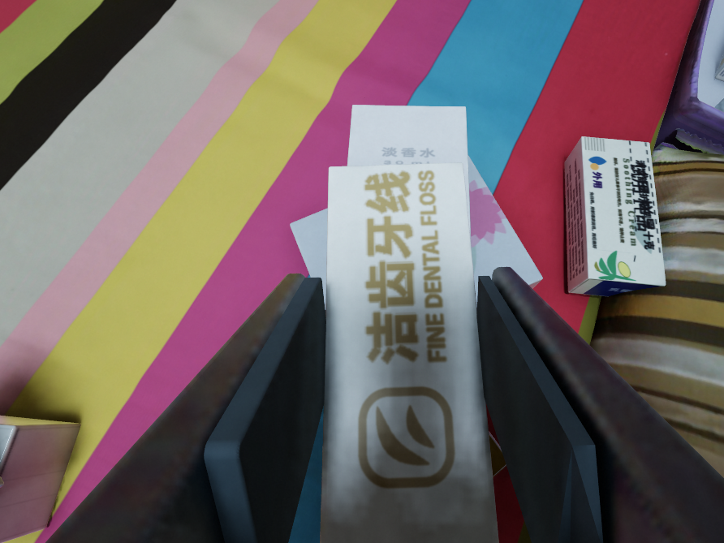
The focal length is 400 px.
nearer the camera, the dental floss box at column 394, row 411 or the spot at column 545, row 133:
The dental floss box at column 394, row 411.
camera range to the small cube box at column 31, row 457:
163 mm.
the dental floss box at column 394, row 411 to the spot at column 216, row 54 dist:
253 mm.
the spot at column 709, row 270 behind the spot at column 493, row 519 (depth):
83 mm.
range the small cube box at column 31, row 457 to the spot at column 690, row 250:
273 mm.
